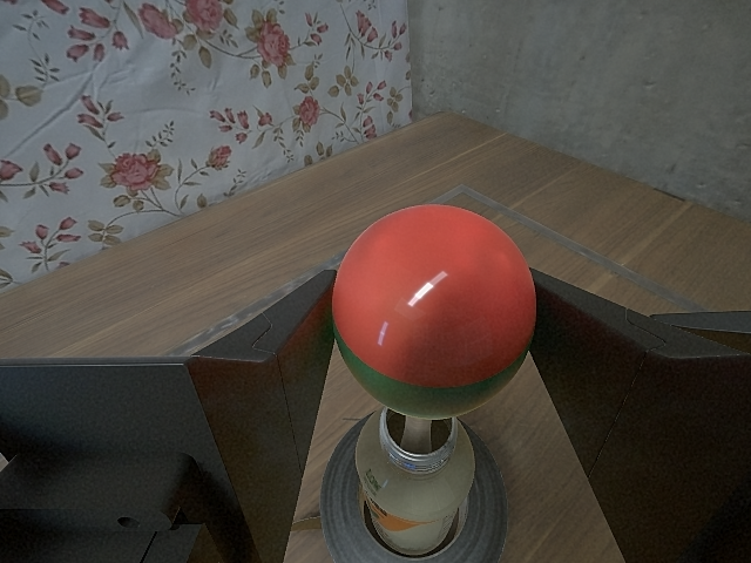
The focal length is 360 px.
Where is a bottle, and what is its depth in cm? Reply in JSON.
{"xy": [408, 499], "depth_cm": 17.4}
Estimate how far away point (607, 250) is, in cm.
48.9
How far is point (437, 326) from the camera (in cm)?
7.3
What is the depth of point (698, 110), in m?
0.499
